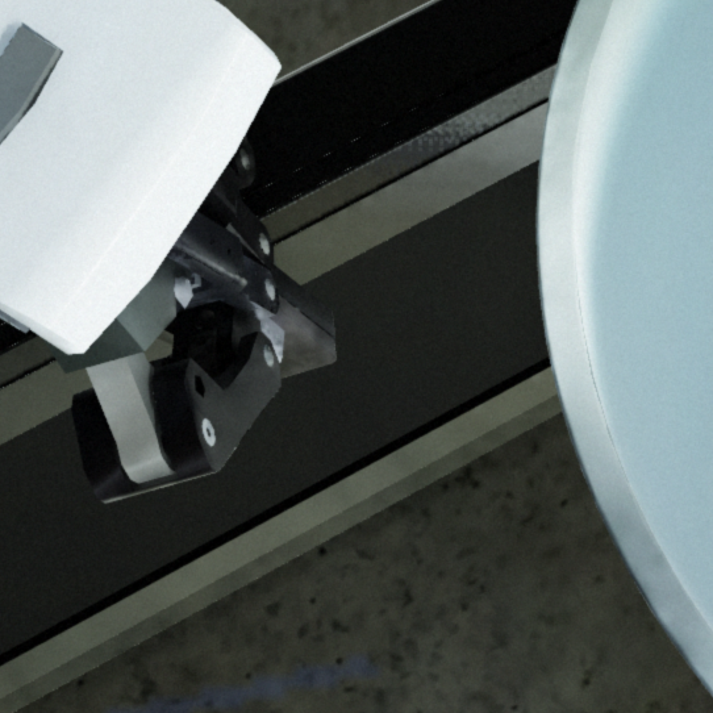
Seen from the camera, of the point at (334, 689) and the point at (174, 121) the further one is the point at (334, 689).
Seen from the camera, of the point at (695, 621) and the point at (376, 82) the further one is the point at (376, 82).
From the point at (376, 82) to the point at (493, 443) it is 0.252 meters.
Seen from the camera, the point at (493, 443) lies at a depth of 0.946 meters.
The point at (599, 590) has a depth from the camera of 0.962 meters.
